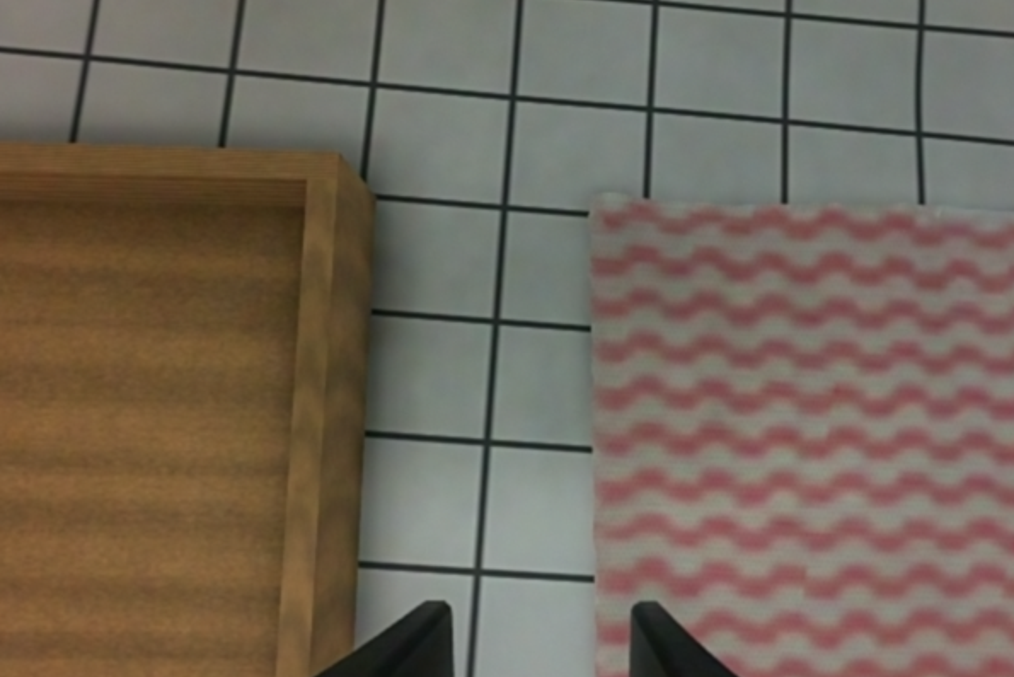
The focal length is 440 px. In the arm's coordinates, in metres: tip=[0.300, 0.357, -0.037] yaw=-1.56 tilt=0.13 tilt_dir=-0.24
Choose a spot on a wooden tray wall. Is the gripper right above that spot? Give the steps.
Wooden tray wall: pixel (312, 555)
Going straight down, the gripper lands at: (546, 571)
Offset right in the picture ≈ -0.059 m
Offset up in the picture ≈ 0.014 m
Picture right, in the arm's axes = (cos(yaw), sin(yaw)) = (cos(-1.56), sin(-1.56)) = (0.011, -1.000)
Picture up, in the arm's axes = (-sin(yaw), cos(yaw)) = (1.000, 0.011)
Move = offset right * picture right + offset up * picture up = -0.059 * (0.011, -1.000) + 0.014 * (1.000, 0.011) = (0.013, 0.059) m
New position = tip + move = (0.300, 0.357) + (0.013, 0.059) = (0.313, 0.416) m
Distance to move = sqrt(0.013^2 + 0.059^2) = 0.060 m
Lined up (within 0.02 m)? 0.060 >= 0.02, so no
